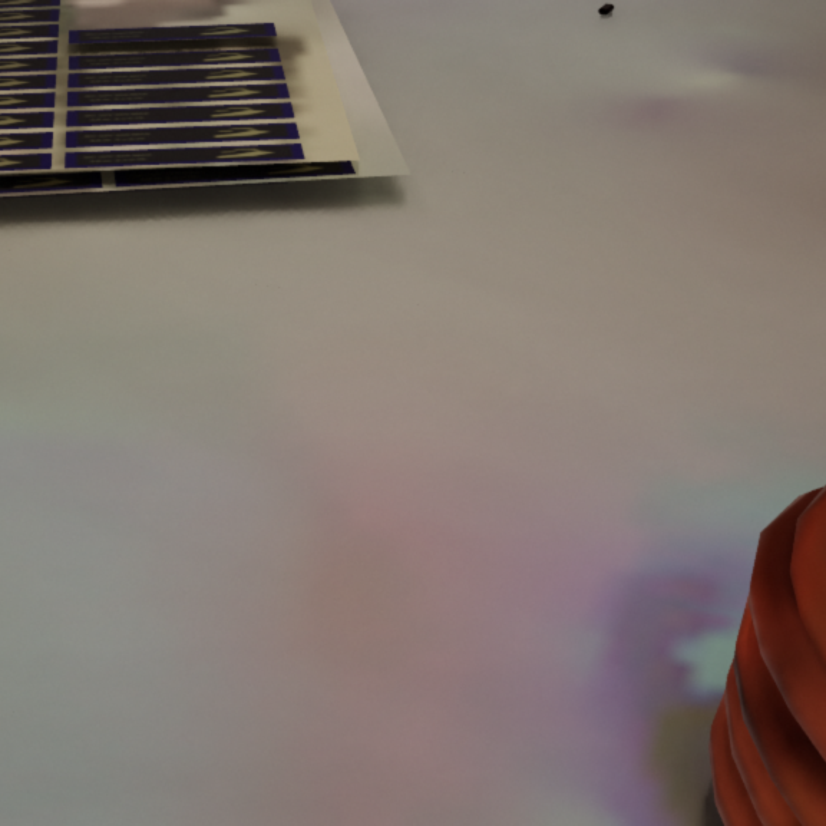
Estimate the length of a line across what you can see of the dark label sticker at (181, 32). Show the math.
Real size: about 5.1 cm
Edge pixels: (68, 37), (275, 29)
Apparent size = sqrt((275 - 68)^2 + (37 - 29)^2) = 207 px
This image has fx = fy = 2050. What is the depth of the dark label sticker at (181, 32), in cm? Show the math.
Distance from the camera = focal length * real size / apparent size = 2050 * 5.1 / 207 = 50.5 cm
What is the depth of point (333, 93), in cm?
47.4
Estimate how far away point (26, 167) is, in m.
0.439
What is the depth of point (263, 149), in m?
0.444
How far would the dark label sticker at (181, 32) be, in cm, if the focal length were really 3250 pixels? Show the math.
Distance from the camera = focal length * real size / apparent size = 3250 * 5.1 / 207 = 80.1 cm
